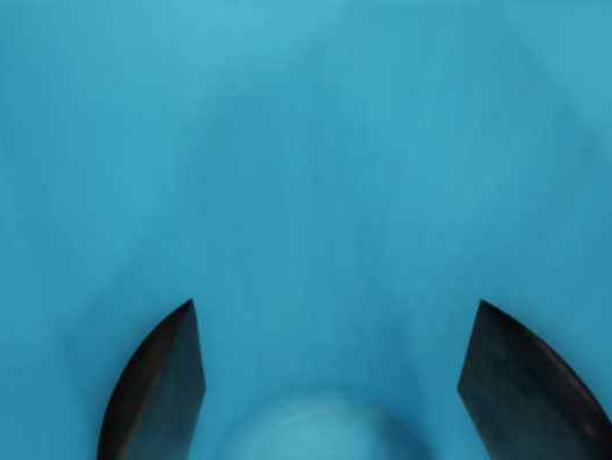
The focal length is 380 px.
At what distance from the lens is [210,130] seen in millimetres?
56

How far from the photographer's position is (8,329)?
0.03 m

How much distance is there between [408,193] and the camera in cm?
6.6

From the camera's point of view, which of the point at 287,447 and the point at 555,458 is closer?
the point at 555,458

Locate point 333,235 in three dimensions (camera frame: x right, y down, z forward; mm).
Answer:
(5, 1, 74)

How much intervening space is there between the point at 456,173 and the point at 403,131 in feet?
0.04

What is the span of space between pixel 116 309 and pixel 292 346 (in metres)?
0.05

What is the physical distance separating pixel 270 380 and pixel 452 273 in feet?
0.16

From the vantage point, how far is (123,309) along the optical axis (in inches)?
1.94

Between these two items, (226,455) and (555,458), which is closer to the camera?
(555,458)

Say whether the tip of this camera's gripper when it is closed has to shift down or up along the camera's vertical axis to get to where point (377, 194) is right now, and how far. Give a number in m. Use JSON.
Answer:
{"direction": "up", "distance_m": 0.024}

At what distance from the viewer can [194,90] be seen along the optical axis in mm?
52

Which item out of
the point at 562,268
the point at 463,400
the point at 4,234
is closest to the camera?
the point at 4,234

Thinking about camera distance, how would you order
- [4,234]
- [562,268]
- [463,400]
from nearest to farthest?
[4,234] → [562,268] → [463,400]

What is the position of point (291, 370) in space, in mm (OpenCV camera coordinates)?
(-4, 34, 92)

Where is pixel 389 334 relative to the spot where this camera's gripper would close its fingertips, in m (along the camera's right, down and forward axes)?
(0.013, 0.005, 0.006)

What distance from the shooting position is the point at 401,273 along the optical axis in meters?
0.07

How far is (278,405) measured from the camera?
0.10 meters

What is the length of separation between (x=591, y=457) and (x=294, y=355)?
0.06 metres

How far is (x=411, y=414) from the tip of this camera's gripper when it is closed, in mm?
34

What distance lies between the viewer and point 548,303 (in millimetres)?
54

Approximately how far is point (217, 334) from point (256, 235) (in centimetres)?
2.1

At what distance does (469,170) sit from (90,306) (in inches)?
2.19

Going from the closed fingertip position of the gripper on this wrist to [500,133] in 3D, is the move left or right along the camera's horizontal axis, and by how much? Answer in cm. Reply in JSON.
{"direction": "right", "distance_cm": 2.3}

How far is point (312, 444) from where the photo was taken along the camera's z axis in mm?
90

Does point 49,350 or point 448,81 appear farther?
point 448,81

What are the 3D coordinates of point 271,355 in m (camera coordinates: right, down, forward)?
(-0.008, 0.029, 0.086)
